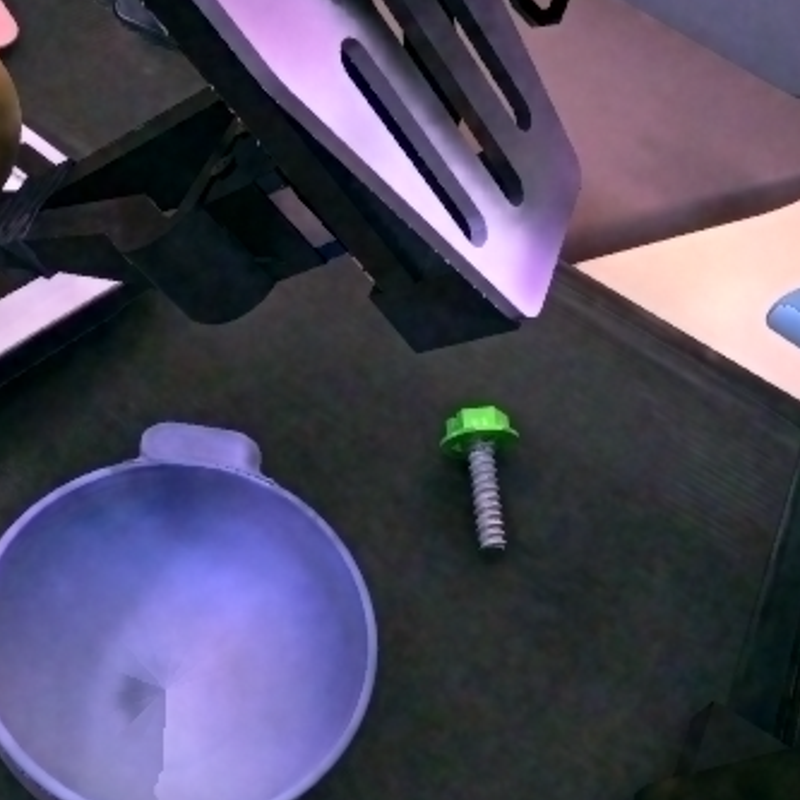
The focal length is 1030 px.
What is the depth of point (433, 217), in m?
0.154
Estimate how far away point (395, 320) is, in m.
0.183
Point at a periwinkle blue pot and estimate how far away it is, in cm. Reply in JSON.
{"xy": [169, 690], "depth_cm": 34.9}
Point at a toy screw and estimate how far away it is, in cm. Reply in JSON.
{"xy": [472, 431], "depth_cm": 43.0}
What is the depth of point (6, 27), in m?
0.518
